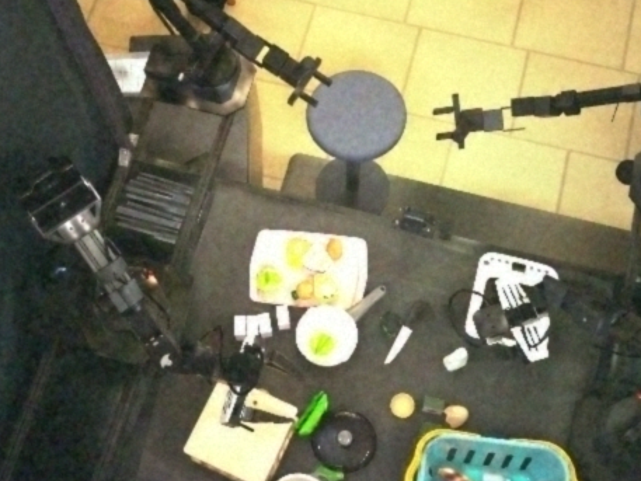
How far is the surface at (274, 202) from where the picture was taken? No need to be exact.
1.8 metres
is the camera less than 1 metre away from the surface at (515, 464)
no
What is the depth value of the surface at (173, 477)? No need to be exact.
1.6 metres
What's the distance from my viewpoint to the surface at (251, 396)? No need to be exact.
1.6 metres
Depth to the surface at (595, 356), please. No need to be exact.
1.7 metres
Depth of the surface at (2, 394) from the viewer? No need to be exact.
1.7 metres
